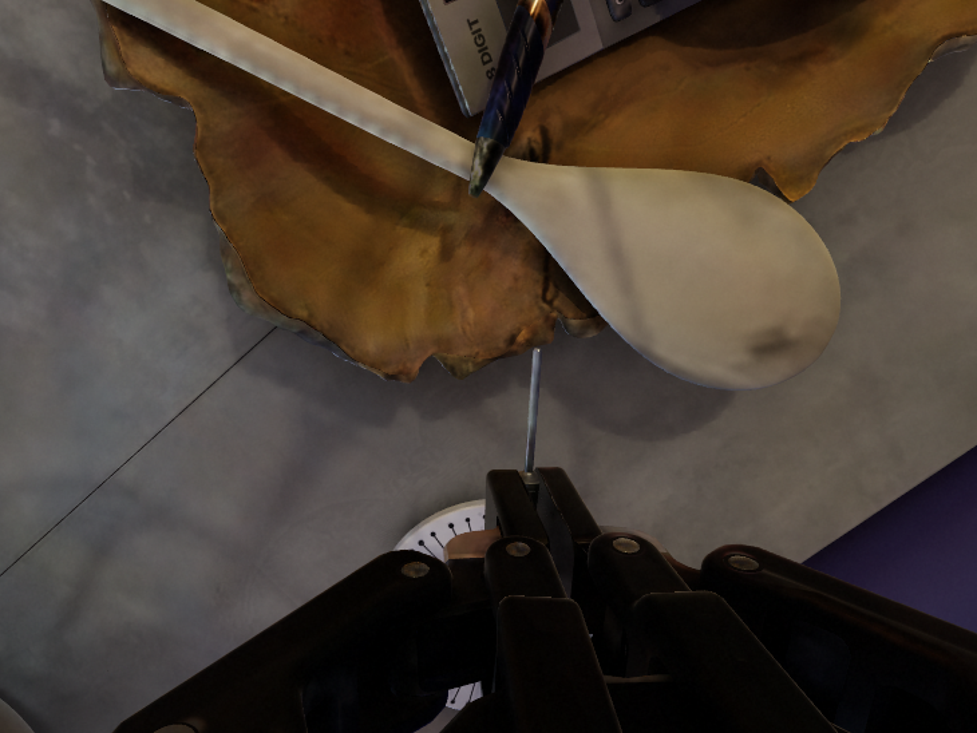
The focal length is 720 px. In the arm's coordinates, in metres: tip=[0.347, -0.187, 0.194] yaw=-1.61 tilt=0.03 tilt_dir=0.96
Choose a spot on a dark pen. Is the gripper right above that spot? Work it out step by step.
Dark pen: at (517, 83)
Going straight down, the gripper lands at: (478, 384)
Gap right in the image ≈ 0.001 m
Gap up in the image ≈ 0.099 m
Image right, in the arm's axes = (cos(yaw), sin(yaw)) = (cos(-1.61), sin(-1.61)) = (-0.039, -0.999)
Image up, in the arm's axes = (-sin(yaw), cos(yaw)) = (0.999, -0.039)
Move = gap right × image right + gap up × image up = 0.001 × (-0.039, -0.999) + 0.099 × (0.999, -0.039) = (0.099, -0.005) m
New position = tip + move = (0.347, -0.187) + (0.099, -0.005) = (0.446, -0.192) m
Length of the move = √(0.099² + (-0.005)²) = 0.099 m
Lined up (within 0.02 m)? 0.099 ≥ 0.02, so no
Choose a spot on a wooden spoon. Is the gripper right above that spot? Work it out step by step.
Wooden spoon: at (636, 250)
Going straight down, the gripper lands at: (478, 384)
Gap right in the image ≈ 0.042 m
Gap up in the image ≈ 0.055 m
Image right, in the arm's axes = (cos(yaw), sin(yaw)) = (cos(-1.61), sin(-1.61)) = (-0.039, -0.999)
Image up, in the arm's axes = (-sin(yaw), cos(yaw)) = (0.999, -0.039)
Move = gap right × image right + gap up × image up = 0.042 × (-0.039, -0.999) + 0.055 × (0.999, -0.039) = (0.053, -0.044) m
New position = tip + move = (0.347, -0.187) + (0.053, -0.044) = (0.400, -0.231) m
Length of the move = √(0.053² + (-0.044)²) = 0.069 m
Lined up (within 0.02 m)? 0.069 ≥ 0.02, so no
